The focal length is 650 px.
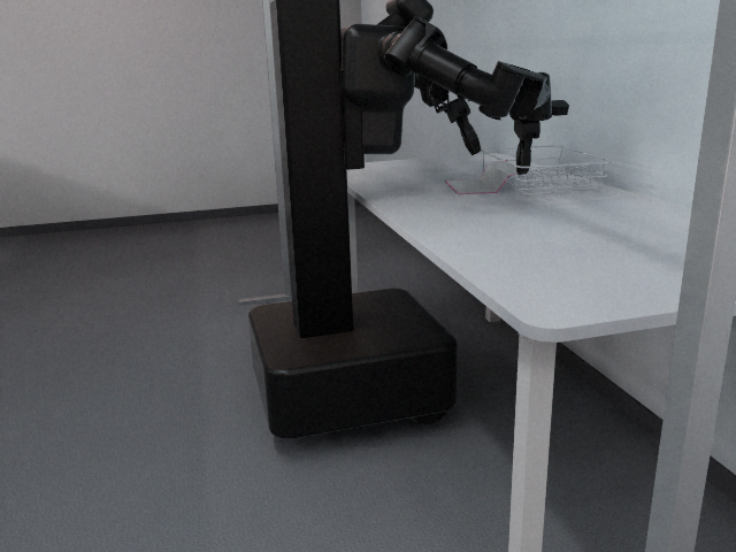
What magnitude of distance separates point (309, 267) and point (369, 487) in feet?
2.23

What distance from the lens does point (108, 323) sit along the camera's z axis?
120.80 inches

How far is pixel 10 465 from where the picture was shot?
2.01 metres

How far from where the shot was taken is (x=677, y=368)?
1.820ft

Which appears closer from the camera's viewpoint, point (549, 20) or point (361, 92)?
point (361, 92)

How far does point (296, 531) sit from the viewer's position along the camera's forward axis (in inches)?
66.44

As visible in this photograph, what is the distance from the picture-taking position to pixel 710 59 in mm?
1668

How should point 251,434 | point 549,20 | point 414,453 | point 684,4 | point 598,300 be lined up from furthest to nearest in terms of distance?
1. point 549,20
2. point 251,434
3. point 414,453
4. point 684,4
5. point 598,300

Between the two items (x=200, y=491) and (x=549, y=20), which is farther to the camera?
(x=549, y=20)

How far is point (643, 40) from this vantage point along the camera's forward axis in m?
1.90

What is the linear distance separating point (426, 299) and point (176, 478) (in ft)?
5.42

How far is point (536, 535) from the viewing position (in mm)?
1303

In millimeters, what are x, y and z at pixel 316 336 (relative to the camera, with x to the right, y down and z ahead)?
(-167, 197, 2104)

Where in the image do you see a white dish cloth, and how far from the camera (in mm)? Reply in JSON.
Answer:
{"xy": [493, 175], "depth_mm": 2170}

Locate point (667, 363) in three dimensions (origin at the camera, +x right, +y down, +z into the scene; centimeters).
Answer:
(90.9, 26.7, 196.0)

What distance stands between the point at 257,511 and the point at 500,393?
0.99 metres

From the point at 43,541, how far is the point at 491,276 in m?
1.35

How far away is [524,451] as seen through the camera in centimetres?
123.2
